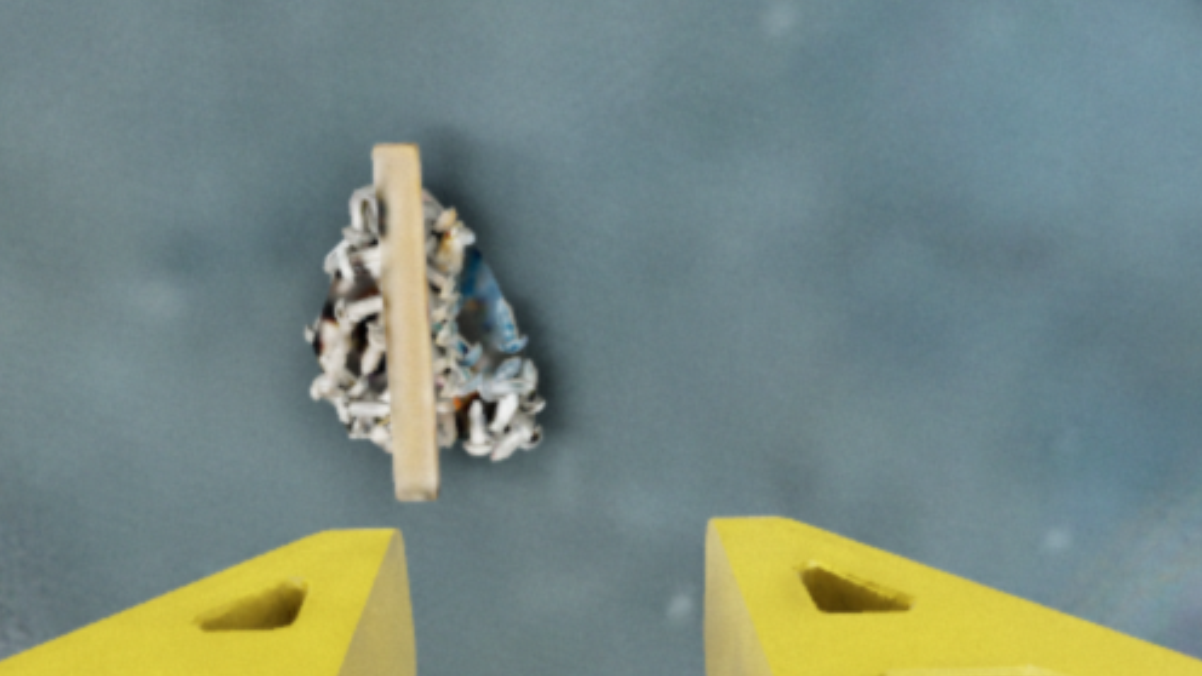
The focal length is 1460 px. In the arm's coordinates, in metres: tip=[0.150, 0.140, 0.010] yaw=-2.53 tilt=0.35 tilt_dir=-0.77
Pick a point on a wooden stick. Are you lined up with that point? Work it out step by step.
Wooden stick: at (415, 476)
Where the gripper would land: (607, 234)
Offset right in the picture ≈ -0.024 m
Offset up in the picture ≈ -0.027 m
Picture right, in the arm's axes = (cos(yaw), sin(yaw)) = (cos(-2.53), sin(-2.53)) = (-0.819, -0.574)
Picture up, in the arm's axes = (-sin(yaw), cos(yaw)) = (0.574, -0.819)
Move = offset right · picture right + offset up · picture up = -0.024 · (-0.819, -0.574) + (-0.027) · (0.574, -0.819) = (0.004, 0.036) m
Goal = tip + move = (0.150, 0.140) + (0.004, 0.036) = (0.154, 0.176) m
Distance to move = √(0.004² + 0.036²) = 0.036 m
Lined up (within 0.02 m)? 0.036 ≥ 0.02, so no
